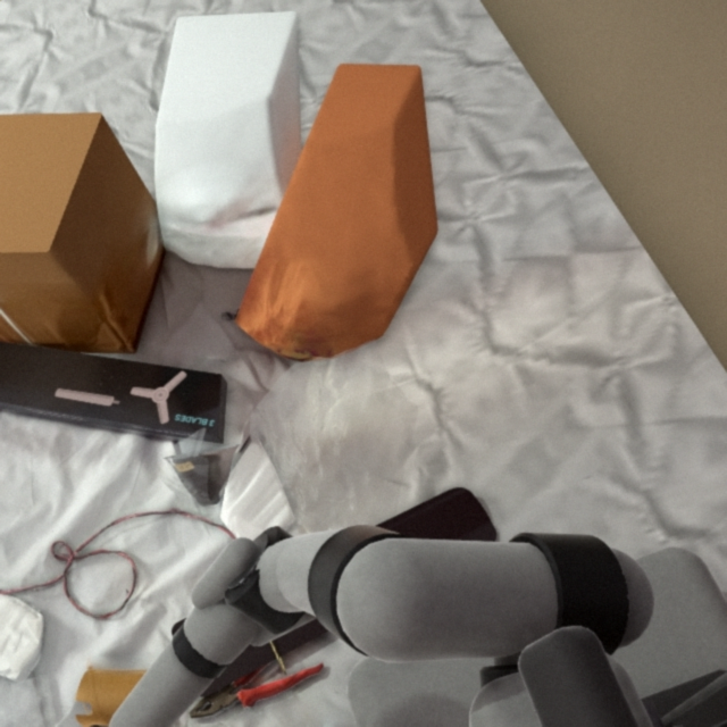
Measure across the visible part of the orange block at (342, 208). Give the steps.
Real span ≈ 29.1 cm
Edges: (288, 186), (431, 244)
Apparent span = √((431 - 288)² + (244 - 186)²) = 154 px
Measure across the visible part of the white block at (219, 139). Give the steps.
Real span ≈ 30.1 cm
Edges: (155, 139), (301, 139)
Apparent span = 301 - 155 = 146 px
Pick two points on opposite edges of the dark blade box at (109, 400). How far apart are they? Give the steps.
Real span ≈ 12.7 cm
Edges: (106, 425), (116, 358)
Apparent span = √((116 - 106)² + (425 - 358)²) = 68 px
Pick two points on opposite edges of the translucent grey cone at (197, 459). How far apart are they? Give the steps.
Real span ≈ 14.7 cm
Edges: (188, 515), (203, 428)
Apparent span = √((203 - 188)² + (515 - 428)²) = 88 px
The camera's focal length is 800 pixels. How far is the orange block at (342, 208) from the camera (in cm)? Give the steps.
Depth = focal length · real span / apparent span = 800 · 29.1 / 154 = 151.2 cm
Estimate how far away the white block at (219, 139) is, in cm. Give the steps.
Depth = focal length · real span / apparent span = 800 · 30.1 / 146 = 164.9 cm
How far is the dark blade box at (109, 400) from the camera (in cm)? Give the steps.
Depth = focal length · real span / apparent span = 800 · 12.7 / 68 = 149.4 cm
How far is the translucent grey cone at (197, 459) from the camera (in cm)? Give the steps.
Depth = focal length · real span / apparent span = 800 · 14.7 / 88 = 133.6 cm
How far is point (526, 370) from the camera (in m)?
1.352
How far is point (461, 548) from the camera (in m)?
0.563
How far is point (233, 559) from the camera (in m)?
0.764
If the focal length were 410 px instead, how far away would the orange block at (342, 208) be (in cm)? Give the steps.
Depth = focal length · real span / apparent span = 410 · 29.1 / 154 = 77.5 cm
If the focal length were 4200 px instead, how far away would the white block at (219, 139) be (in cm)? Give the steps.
Depth = focal length · real span / apparent span = 4200 · 30.1 / 146 = 865.9 cm
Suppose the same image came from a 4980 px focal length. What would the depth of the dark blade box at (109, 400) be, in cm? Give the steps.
Depth = focal length · real span / apparent span = 4980 · 12.7 / 68 = 930.1 cm
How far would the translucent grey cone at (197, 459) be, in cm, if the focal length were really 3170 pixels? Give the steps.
Depth = focal length · real span / apparent span = 3170 · 14.7 / 88 = 529.5 cm
